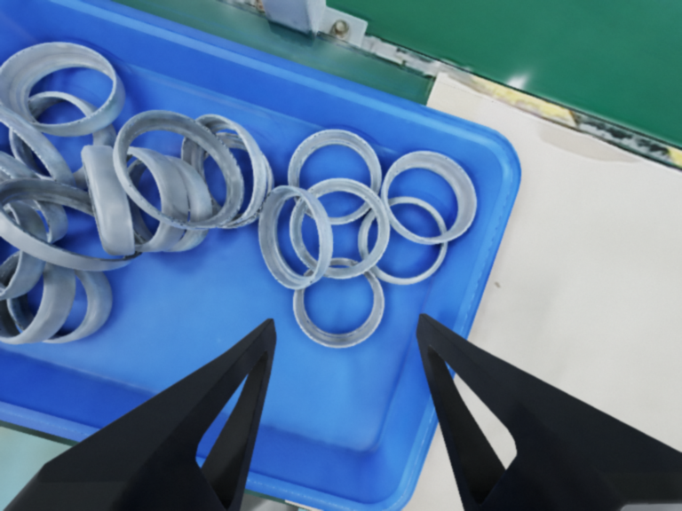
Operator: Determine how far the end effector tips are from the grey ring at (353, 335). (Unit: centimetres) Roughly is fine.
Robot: around 5 centimetres
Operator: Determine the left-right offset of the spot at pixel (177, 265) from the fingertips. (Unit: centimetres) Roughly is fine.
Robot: 12 centimetres left
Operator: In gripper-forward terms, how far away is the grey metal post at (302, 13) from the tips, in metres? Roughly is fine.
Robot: around 0.10 metres
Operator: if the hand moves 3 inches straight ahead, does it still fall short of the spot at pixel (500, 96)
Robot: yes
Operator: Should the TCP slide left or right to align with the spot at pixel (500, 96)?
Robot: right
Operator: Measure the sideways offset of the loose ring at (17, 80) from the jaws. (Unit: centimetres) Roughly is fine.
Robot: 19 centimetres left
